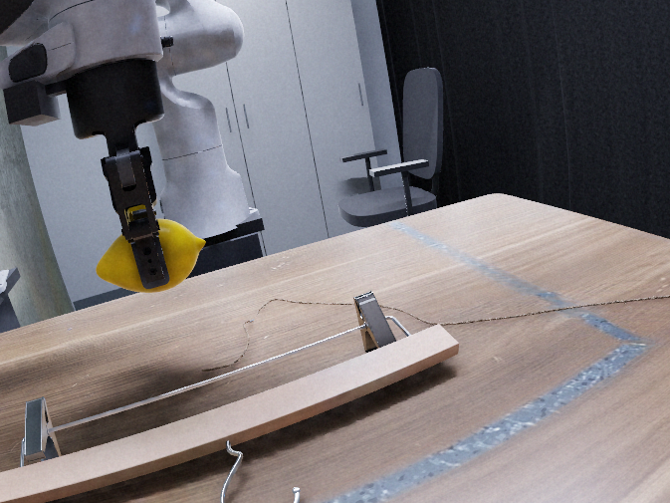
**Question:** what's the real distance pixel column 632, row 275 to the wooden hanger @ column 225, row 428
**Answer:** 40.1 cm

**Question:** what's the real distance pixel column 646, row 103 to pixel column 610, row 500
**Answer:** 177.6 cm

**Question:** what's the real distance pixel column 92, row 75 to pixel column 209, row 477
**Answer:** 28.4 cm

